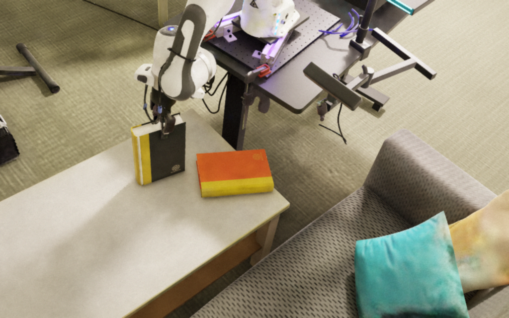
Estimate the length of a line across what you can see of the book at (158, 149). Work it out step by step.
Physical size ≈ 16.9 cm
Opposite edges: (133, 157), (185, 141)
Apparent size = √((185 - 133)² + (157 - 141)²) = 54 px
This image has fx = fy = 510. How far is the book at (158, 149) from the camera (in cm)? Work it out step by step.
Distance = focal length × physical size / apparent size = 510 × 16.9 / 54 = 159.6 cm
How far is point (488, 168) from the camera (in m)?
2.54
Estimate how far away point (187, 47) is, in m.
1.23
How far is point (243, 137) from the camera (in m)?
2.08
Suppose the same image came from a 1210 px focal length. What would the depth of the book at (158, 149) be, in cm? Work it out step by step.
Distance = focal length × physical size / apparent size = 1210 × 16.9 / 54 = 378.7 cm
